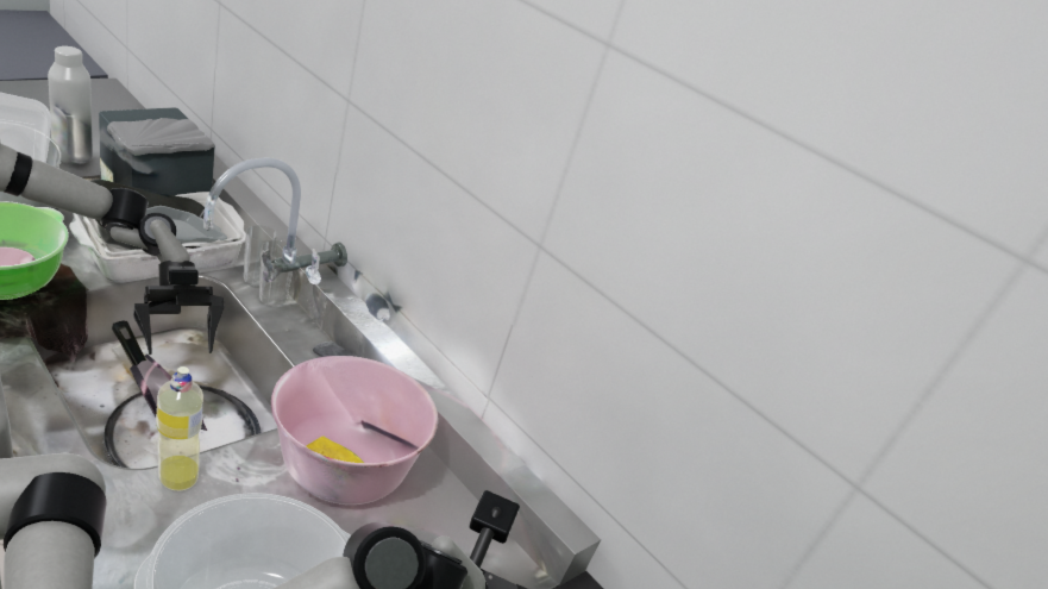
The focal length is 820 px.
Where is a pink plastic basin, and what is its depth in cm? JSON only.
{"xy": [377, 396], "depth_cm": 150.9}
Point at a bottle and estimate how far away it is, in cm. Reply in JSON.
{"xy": [61, 88], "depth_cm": 194.7}
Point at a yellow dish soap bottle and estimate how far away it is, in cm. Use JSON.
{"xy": [182, 392], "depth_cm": 122.4}
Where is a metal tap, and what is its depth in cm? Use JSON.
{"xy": [292, 259], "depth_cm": 166.4}
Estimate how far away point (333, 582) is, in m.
0.682
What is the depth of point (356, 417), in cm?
153.1
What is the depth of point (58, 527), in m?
0.775
